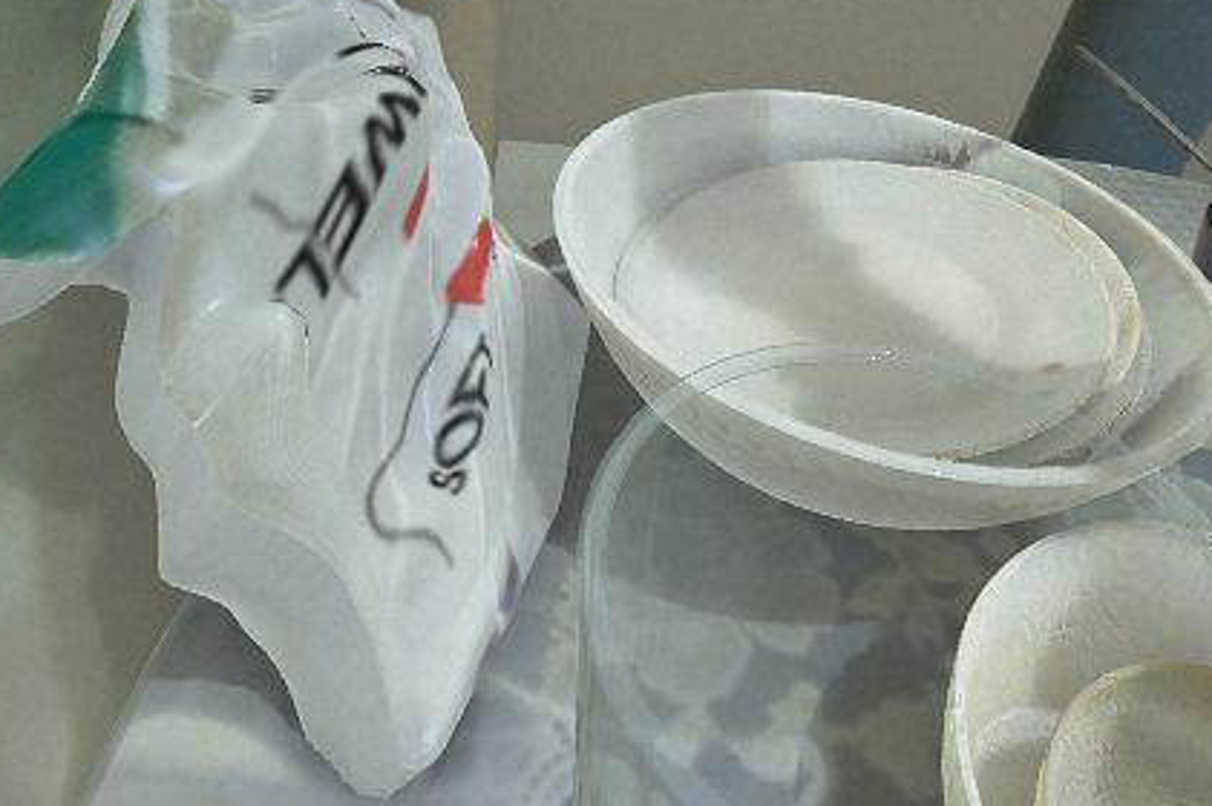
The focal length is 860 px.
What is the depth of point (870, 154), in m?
0.331
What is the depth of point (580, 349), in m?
0.310
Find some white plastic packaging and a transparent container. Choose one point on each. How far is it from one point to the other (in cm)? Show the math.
White plastic packaging: at (323, 335), depth: about 17.8 cm
Transparent container: at (960, 591), depth: about 13.3 cm
Gap across the image: about 12.6 cm
Depth gap = 17.8 - 13.3 = 4.5 cm
Distance = sqrt(gap across the image^2 + depth gap^2) = sqrt(12.6^2 + 4.5^2) = 13.4 cm
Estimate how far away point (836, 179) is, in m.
0.313
